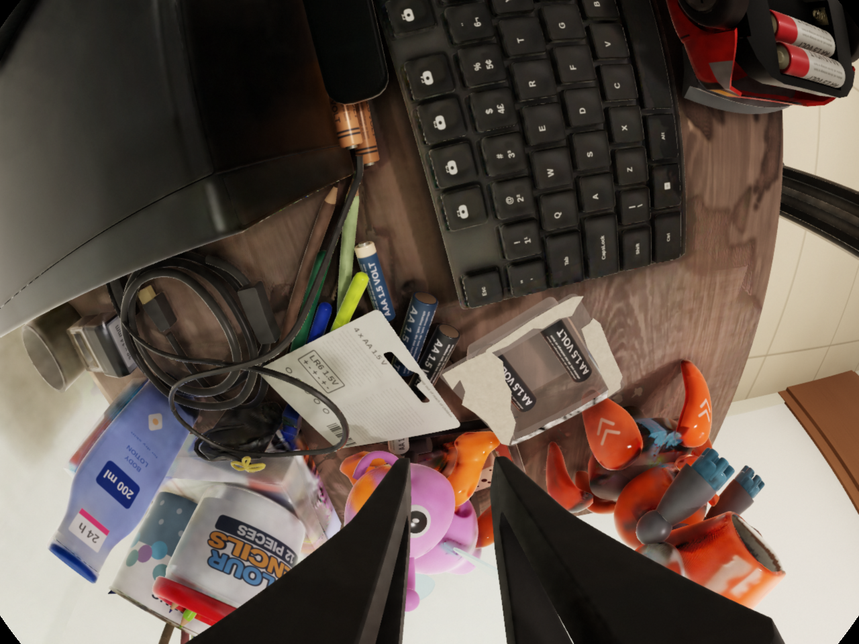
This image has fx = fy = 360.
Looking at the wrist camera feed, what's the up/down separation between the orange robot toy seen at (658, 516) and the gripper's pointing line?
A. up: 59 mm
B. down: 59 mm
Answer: B
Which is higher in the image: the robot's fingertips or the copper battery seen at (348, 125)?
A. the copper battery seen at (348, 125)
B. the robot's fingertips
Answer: A
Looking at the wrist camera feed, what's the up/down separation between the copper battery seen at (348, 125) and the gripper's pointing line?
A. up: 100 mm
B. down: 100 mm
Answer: A
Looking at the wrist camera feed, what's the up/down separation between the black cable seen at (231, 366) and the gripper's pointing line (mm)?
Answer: up: 1 mm
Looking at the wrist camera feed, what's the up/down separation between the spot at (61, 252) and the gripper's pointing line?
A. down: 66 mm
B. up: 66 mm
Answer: B
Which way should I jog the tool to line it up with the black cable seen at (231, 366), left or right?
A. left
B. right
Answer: A
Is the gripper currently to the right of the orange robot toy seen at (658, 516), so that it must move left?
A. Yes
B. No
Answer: B
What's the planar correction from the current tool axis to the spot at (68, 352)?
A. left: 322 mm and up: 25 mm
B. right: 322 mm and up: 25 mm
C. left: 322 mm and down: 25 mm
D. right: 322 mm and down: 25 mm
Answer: C
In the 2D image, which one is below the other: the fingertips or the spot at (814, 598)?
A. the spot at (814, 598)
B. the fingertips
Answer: A
